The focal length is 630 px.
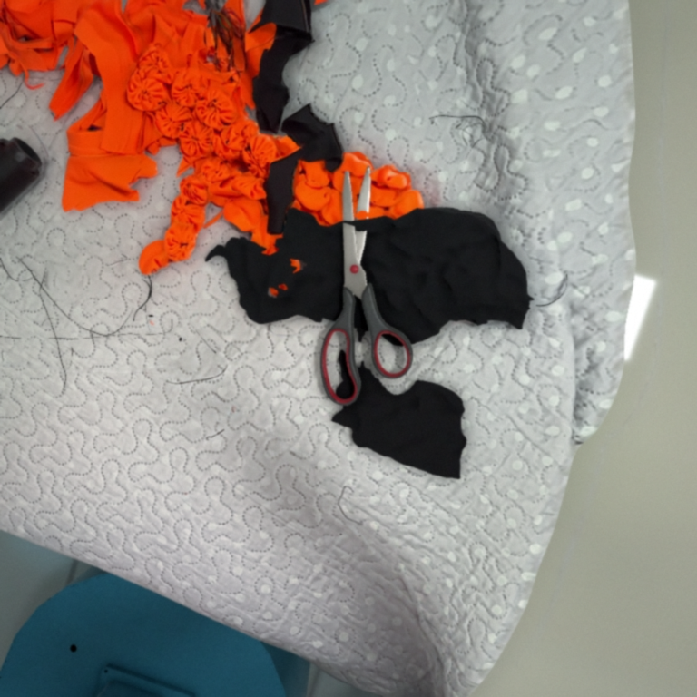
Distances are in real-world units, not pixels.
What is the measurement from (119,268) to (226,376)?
0.15 meters

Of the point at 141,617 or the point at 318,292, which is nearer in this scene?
the point at 318,292

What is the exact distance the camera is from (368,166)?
0.55 m

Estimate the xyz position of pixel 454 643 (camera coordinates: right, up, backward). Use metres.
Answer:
(0.100, -0.278, -0.594)

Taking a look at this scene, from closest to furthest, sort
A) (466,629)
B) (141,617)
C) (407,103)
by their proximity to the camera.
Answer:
1. (407,103)
2. (466,629)
3. (141,617)

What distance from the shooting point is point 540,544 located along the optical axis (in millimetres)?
567

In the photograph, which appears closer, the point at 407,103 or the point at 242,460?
the point at 407,103

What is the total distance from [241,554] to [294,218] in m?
0.32

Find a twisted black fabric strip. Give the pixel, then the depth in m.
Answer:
(312,143), 0.564 m

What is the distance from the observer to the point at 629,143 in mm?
549

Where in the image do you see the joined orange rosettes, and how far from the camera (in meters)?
[240, 163], 0.589 meters

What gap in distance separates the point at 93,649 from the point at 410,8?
1.16 m

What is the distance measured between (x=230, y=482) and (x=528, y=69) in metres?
0.45

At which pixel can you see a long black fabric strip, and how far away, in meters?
(289, 17), 0.532 meters

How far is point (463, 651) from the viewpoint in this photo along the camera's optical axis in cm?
58.6

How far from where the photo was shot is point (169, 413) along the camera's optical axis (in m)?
0.62

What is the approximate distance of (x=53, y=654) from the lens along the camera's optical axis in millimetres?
1155

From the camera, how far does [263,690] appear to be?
1117mm

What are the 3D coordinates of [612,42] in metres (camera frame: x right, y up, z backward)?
(0.224, 0.260, -0.534)

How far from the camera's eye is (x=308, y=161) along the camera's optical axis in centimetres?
56.6
